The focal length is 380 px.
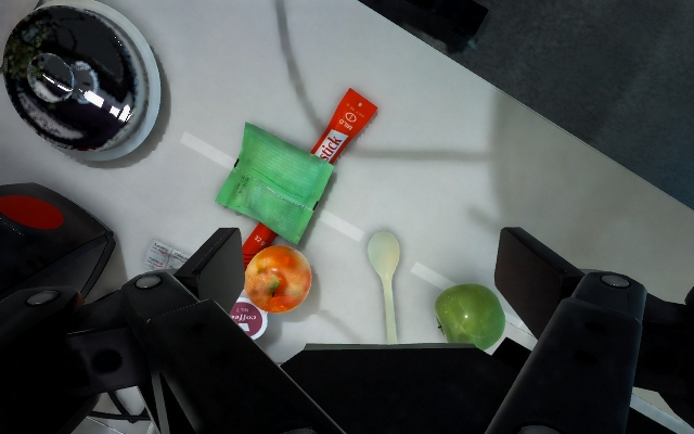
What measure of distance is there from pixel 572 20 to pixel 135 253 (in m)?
1.304

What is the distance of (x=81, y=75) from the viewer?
0.344 m

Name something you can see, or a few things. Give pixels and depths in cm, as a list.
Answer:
- red packet [357, 113]: 37.4 cm
- green apple [477, 322]: 35.4 cm
- green snack packet [292, 177]: 37.7 cm
- pale spoon [380, 251]: 41.1 cm
- silver lid [84, 99]: 35.0 cm

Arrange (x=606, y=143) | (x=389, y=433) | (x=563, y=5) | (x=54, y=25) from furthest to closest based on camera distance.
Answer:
1. (x=606, y=143)
2. (x=563, y=5)
3. (x=54, y=25)
4. (x=389, y=433)

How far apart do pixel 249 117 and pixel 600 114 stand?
1.216 m

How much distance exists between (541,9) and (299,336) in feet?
3.915

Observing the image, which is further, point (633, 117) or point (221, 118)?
point (633, 117)

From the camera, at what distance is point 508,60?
3.780 feet

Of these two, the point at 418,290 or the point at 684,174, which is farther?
the point at 684,174

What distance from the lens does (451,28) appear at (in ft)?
3.731

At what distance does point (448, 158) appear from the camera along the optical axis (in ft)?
1.269

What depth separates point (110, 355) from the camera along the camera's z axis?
7.6 centimetres

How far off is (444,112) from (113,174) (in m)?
0.355

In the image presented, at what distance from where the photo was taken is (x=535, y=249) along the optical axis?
10.4 centimetres

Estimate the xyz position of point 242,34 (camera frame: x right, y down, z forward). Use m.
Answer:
(-0.102, -0.178, 0.366)

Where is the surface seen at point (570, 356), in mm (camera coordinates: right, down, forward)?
(31, 19, 51)

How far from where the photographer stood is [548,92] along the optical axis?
1170 mm

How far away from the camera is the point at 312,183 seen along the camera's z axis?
382 mm
